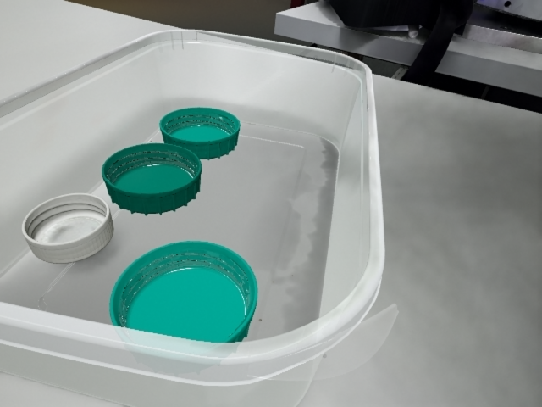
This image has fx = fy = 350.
The real width of the green cap located at (132, 178) is roughly 3.8 cm.
In the comparison between the green cap located at (132, 178) and the small white cap located at (65, 220), the closer to the camera is the small white cap.
